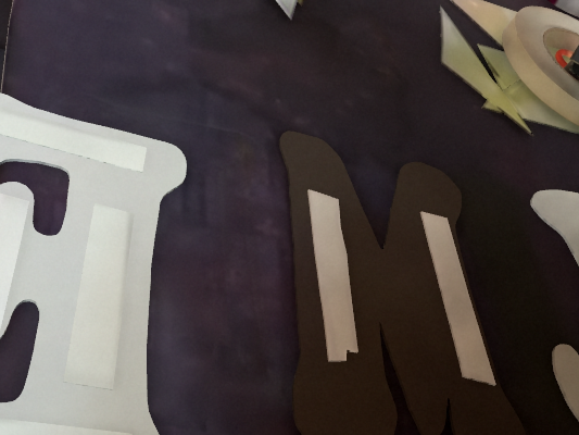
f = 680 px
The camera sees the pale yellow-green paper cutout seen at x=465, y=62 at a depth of 52.8 cm.
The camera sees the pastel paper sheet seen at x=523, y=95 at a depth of 53.6 cm.
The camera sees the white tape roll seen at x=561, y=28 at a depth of 59.3 cm.
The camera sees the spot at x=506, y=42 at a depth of 56.2 cm.
